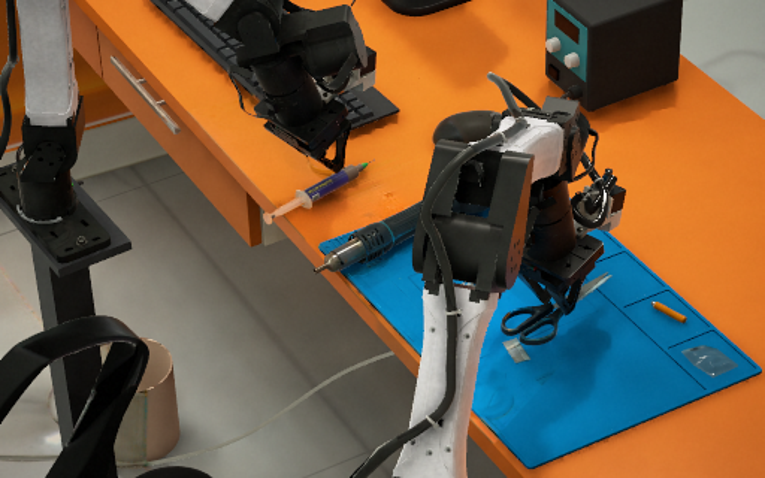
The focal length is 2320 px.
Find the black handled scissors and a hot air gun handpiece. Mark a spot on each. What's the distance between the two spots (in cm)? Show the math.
Black handled scissors: pixel (544, 317), depth ≈ 252.1 cm
Hot air gun handpiece: pixel (377, 236), depth ≈ 266.0 cm
Difference across the image ≈ 20.2 cm
Depth difference = 266.0 − 252.1 = 13.9 cm
Straight-line distance = √(difference across the image² + depth difference²) = √(20.2² + 13.9²) = 24.5 cm
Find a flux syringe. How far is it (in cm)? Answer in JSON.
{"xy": [316, 191], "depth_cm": 276.6}
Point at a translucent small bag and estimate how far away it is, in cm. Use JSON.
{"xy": [714, 365], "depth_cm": 251.1}
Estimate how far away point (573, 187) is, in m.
2.787
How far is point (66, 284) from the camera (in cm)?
280.6
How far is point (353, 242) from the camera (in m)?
2.655
